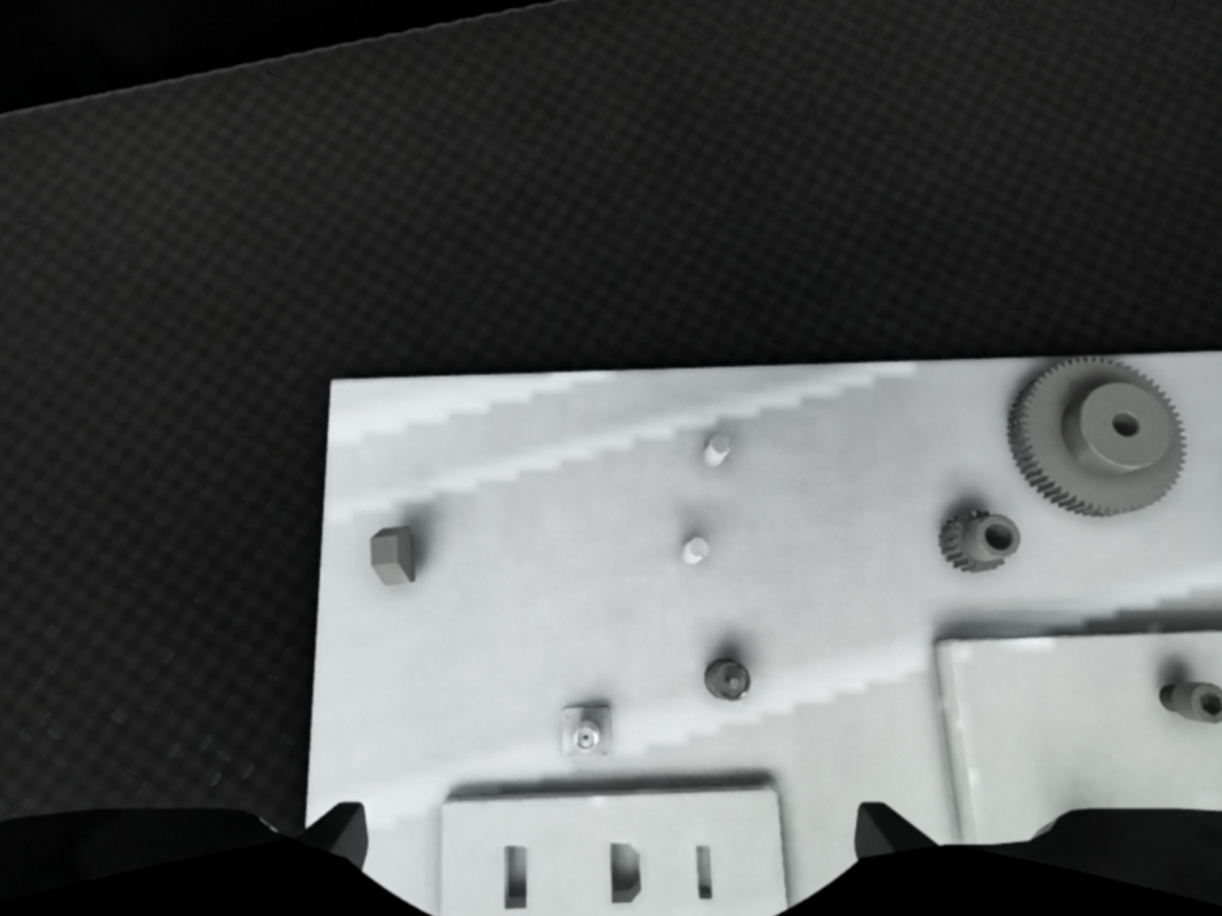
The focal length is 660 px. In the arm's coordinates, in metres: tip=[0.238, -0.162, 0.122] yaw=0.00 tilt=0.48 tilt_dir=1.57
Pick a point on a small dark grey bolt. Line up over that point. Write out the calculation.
Small dark grey bolt: pixel (1196, 703)
Where the gripper would land: (607, 729)
Error right in the picture ≈ 0.192 m
Error up in the picture ≈ 0.012 m
Picture right, in the arm's axes = (cos(yaw), sin(yaw)) = (cos(0.00), sin(0.00)) = (1.000, 0.000)
Picture up, in the arm's axes = (-sin(yaw), cos(yaw)) = (0.000, 1.000)
Move = error right × picture right + error up × picture up = 0.192 × (1.000, 0.000) + 0.012 × (0.000, 1.000) = (0.192, 0.012) m
Goal = tip + move = (0.238, -0.162) + (0.192, 0.012) = (0.430, -0.150) m
Length of the move = √(0.192² + 0.012²) = 0.192 m
Lined up before moving (within 0.02 m)? 0.192 ≥ 0.02, so no
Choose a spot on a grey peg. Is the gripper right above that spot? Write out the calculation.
Grey peg: pixel (390, 557)
Where the gripper would land: (607, 729)
Error right in the picture ≈ -0.076 m
Error up in the picture ≈ 0.060 m
Picture right, in the arm's axes = (cos(yaw), sin(yaw)) = (cos(0.00), sin(0.00)) = (1.000, 0.000)
Picture up, in the arm's axes = (-sin(yaw), cos(yaw)) = (0.000, 1.000)
Move = error right × picture right + error up × picture up = -0.076 × (1.000, 0.000) + 0.060 × (0.000, 1.000) = (-0.076, 0.060) m
Goal = tip + move = (0.238, -0.162) + (-0.076, 0.060) = (0.162, -0.102) m
Length of the move = √((-0.076)² + 0.060²) = 0.097 m
Lined up (within 0.02 m)? 0.097 ≥ 0.02, so no
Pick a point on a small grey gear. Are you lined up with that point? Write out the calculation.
Small grey gear: pixel (974, 531)
Where the gripper would land: (607, 729)
Error right in the picture ≈ 0.132 m
Error up in the picture ≈ 0.071 m
Picture right, in the arm's axes = (cos(yaw), sin(yaw)) = (cos(0.00), sin(0.00)) = (1.000, 0.000)
Picture up, in the arm's axes = (-sin(yaw), cos(yaw)) = (0.000, 1.000)
Move = error right × picture right + error up × picture up = 0.132 × (1.000, 0.000) + 0.071 × (0.000, 1.000) = (0.132, 0.071) m
Goal = tip + move = (0.238, -0.162) + (0.132, 0.071) = (0.370, -0.091) m
Length of the move = √(0.132² + 0.071²) = 0.150 m
Lined up (within 0.02 m)? 0.150 ≥ 0.02, so no
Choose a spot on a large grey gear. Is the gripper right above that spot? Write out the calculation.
Large grey gear: pixel (1094, 434)
Where the gripper would land: (607, 729)
Error right in the picture ≈ 0.179 m
Error up in the picture ≈ 0.106 m
Picture right, in the arm's axes = (cos(yaw), sin(yaw)) = (cos(0.00), sin(0.00)) = (1.000, 0.000)
Picture up, in the arm's axes = (-sin(yaw), cos(yaw)) = (0.000, 1.000)
Move = error right × picture right + error up × picture up = 0.179 × (1.000, 0.000) + 0.106 × (0.000, 1.000) = (0.179, 0.106) m
Goal = tip + move = (0.238, -0.162) + (0.179, 0.106) = (0.417, -0.056) m
Length of the move = √(0.179² + 0.106²) = 0.208 m
Lined up (within 0.02 m)? 0.208 ≥ 0.02, so no
